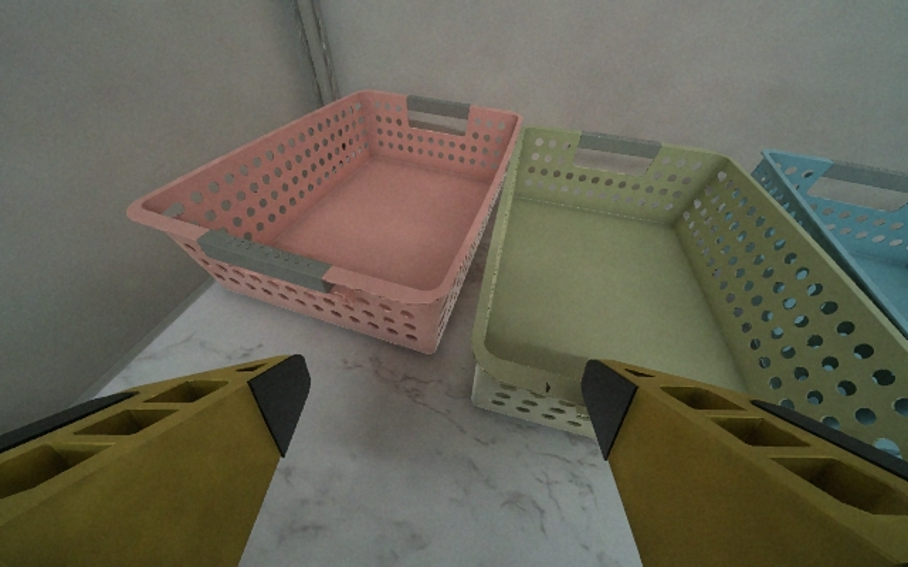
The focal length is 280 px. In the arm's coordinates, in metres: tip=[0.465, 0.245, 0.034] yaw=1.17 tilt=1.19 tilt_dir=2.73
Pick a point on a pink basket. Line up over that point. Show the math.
Pink basket: pixel (380, 247)
Going straight down, the gripper lands at: (441, 436)
Offset right in the image ≈ -0.068 m
Offset up in the image ≈ 0.169 m
Image right, in the arm's axes = (cos(yaw), sin(yaw)) = (cos(1.17), sin(1.17)) = (0.390, 0.921)
Image up, in the arm's axes = (-sin(yaw), cos(yaw)) = (-0.921, 0.390)
Move = offset right × image right + offset up × image up = -0.068 × (0.390, 0.921) + 0.169 × (-0.921, 0.390) = (-0.182, 0.003) m
Target = tip + move = (0.465, 0.245) + (-0.182, 0.003) = (0.283, 0.248) m
Distance to move = √((-0.182)² + 0.003²) = 0.182 m
Lined up before the move (within 0.02 m)? 0.182 ≥ 0.02, so no
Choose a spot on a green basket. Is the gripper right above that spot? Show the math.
Green basket: pixel (588, 258)
Going straight down, the gripper lands at: (441, 436)
Offset right in the image ≈ 0.145 m
Offset up in the image ≈ 0.168 m
Image right, in the arm's axes = (cos(yaw), sin(yaw)) = (cos(1.17), sin(1.17)) = (0.390, 0.921)
Image up, in the arm's axes = (-sin(yaw), cos(yaw)) = (-0.921, 0.390)
Move = offset right × image right + offset up × image up = 0.145 × (0.390, 0.921) + 0.168 × (-0.921, 0.390) = (-0.098, 0.199) m
Target = tip + move = (0.465, 0.245) + (-0.098, 0.199) = (0.367, 0.444) m
Distance to move = √((-0.098)² + 0.199²) = 0.222 m
Lined up (within 0.02 m)? 0.222 ≥ 0.02, so no
